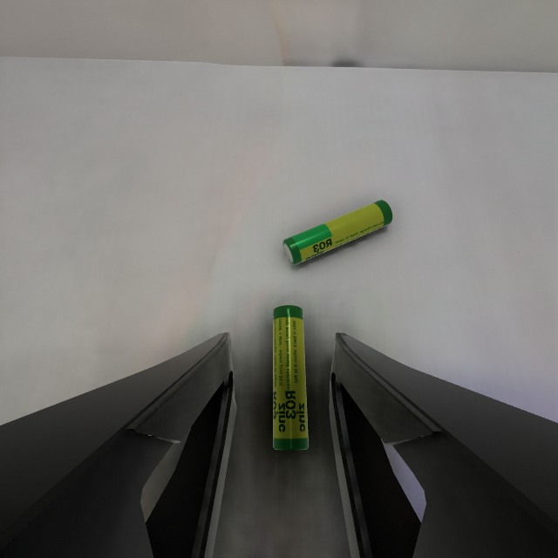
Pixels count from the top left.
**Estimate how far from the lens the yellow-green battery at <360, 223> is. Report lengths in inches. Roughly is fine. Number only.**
5

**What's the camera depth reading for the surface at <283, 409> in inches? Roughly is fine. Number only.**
4

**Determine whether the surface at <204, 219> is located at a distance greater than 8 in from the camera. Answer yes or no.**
no

